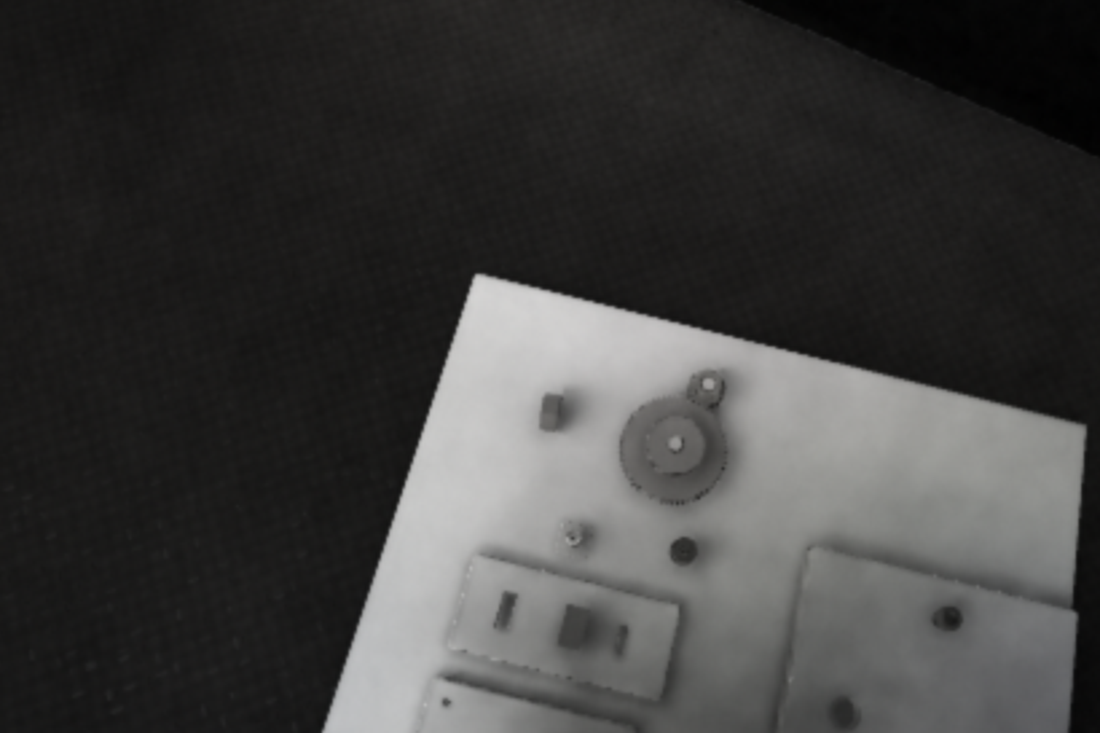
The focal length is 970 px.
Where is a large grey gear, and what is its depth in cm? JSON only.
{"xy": [666, 484], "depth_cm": 54.7}
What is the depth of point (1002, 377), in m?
0.60
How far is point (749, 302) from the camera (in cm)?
60.8
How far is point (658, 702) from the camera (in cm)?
51.7
